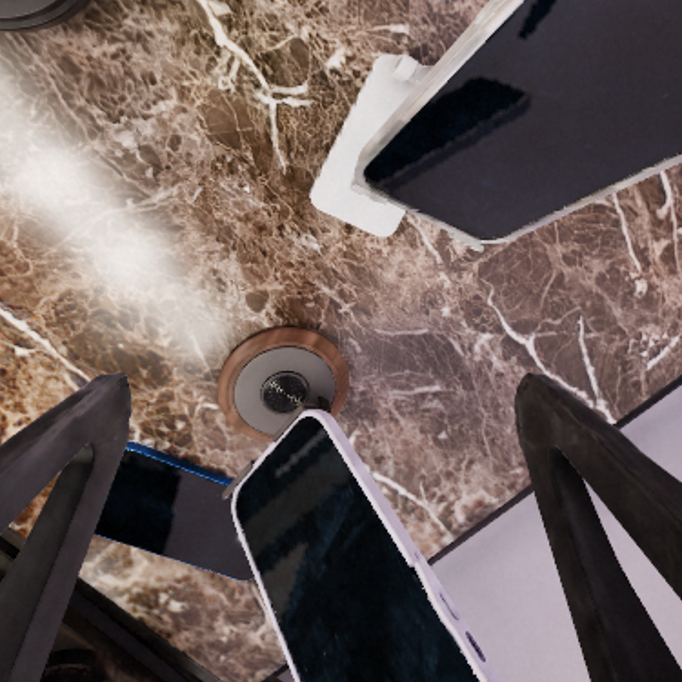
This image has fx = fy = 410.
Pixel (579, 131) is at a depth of 0.11 meters.
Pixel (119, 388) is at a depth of 0.11 meters.
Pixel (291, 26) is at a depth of 0.20 meters.
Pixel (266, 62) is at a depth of 0.21 meters.
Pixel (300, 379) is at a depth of 0.32 meters.
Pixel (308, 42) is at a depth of 0.20 meters.
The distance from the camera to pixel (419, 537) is 0.44 meters.
